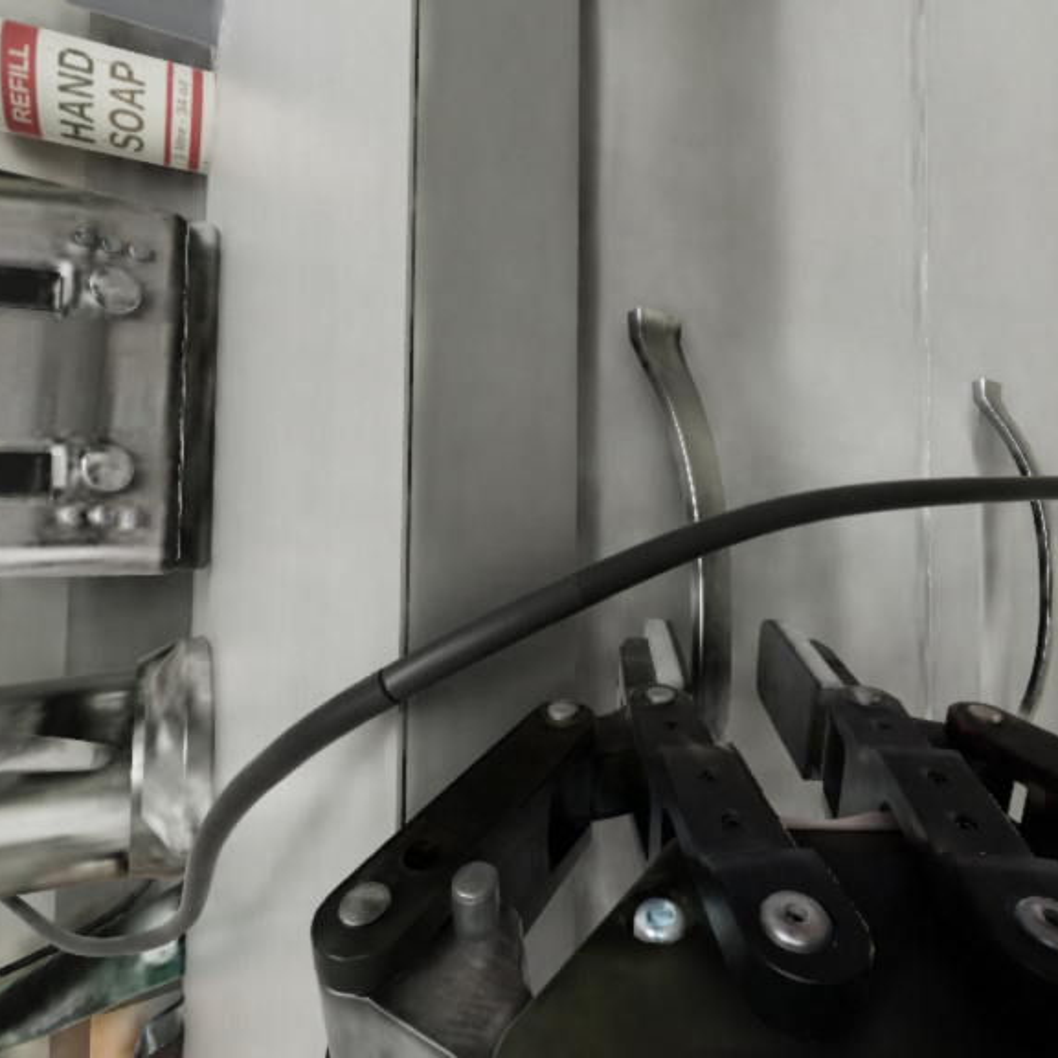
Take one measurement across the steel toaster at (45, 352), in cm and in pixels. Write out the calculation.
Physical size ≈ 25.3 cm
Edge pixels: (45, 180), (45, 576)
Size in the image = 576 − 180 = 396 px
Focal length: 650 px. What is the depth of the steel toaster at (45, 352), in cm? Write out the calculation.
Depth = focal length × physical size / size in the image = 650 × 25.3 / 396 = 41.5 cm
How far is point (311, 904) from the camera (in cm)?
17.4
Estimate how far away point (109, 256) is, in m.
0.43
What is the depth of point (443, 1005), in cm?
7.0
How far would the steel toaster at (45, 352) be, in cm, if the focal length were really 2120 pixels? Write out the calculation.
Depth = focal length × physical size / size in the image = 2120 × 25.3 / 396 = 135.4 cm
